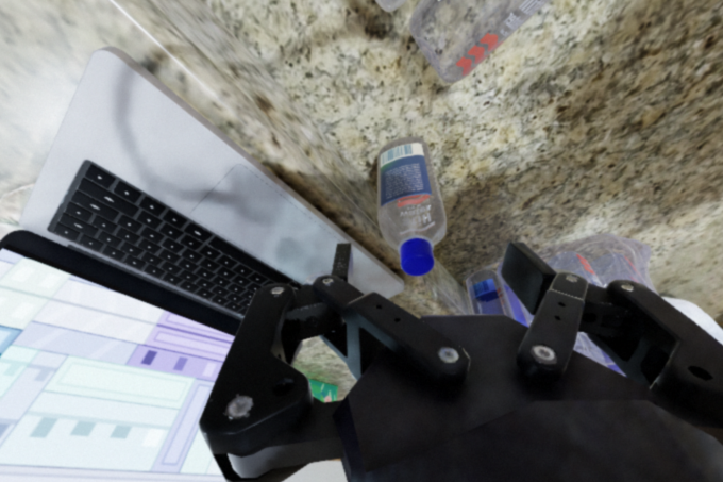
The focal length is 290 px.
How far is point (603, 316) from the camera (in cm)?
11.7
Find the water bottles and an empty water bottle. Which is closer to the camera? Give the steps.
Water bottles: at (483, 287), depth: about 50.3 cm
Empty water bottle: at (400, 199), depth: about 25.8 cm
Comparison: 25.8 < 50.3
Closer to the camera: empty water bottle
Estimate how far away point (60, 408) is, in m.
0.253
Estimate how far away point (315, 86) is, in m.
0.300
